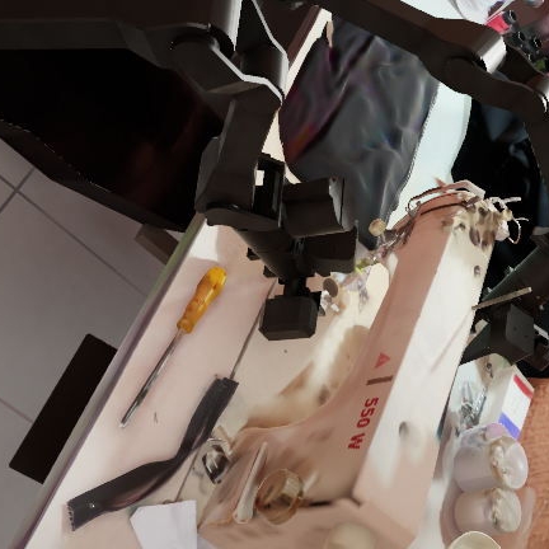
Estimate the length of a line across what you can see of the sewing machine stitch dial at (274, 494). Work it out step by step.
True size ≈ 4.7 cm
Edge pixels: (258, 511), (294, 475)
Size in the image = √((294 - 258)² + (511 - 475)²) = 51 px
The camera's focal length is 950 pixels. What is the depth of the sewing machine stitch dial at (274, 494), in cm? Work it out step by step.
Distance = focal length × true size / size in the image = 950 × 4.7 / 51 = 87.5 cm
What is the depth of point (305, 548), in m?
0.932
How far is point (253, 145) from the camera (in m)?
0.857
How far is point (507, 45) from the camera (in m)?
1.087
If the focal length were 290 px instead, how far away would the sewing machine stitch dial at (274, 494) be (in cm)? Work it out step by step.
Distance = focal length × true size / size in the image = 290 × 4.7 / 51 = 26.7 cm
